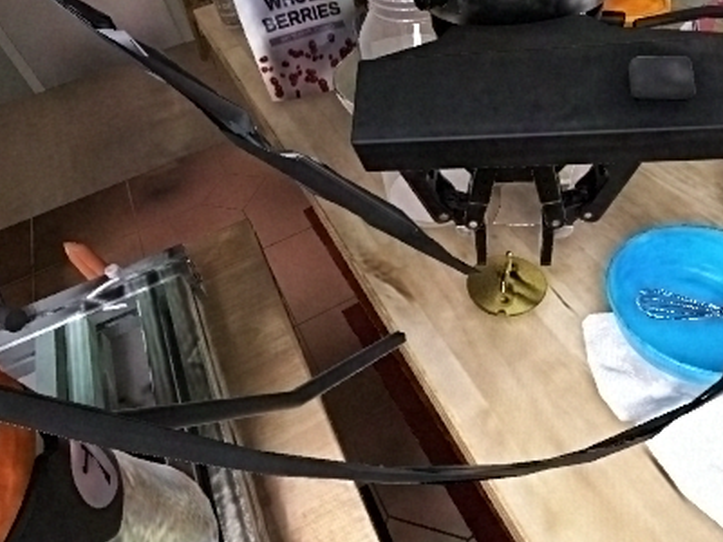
In this image, is the surface at (94, 376) over 300 mm away from the camera? -> yes
What distance separates the surface at (169, 300) from the camera, in mm? -> 450
Need depth of the brass disc at (503, 291) from the camera. Report lengths in mm. -> 374
For this image, determine the depth of the surface at (306, 448). Report lengths in mm. -> 390
Distance of the surface at (449, 186) from the lens, in mm? -> 330
Work out how far the surface at (317, 488) is from the camera's viewpoint. Report lengths in mm. -> 370
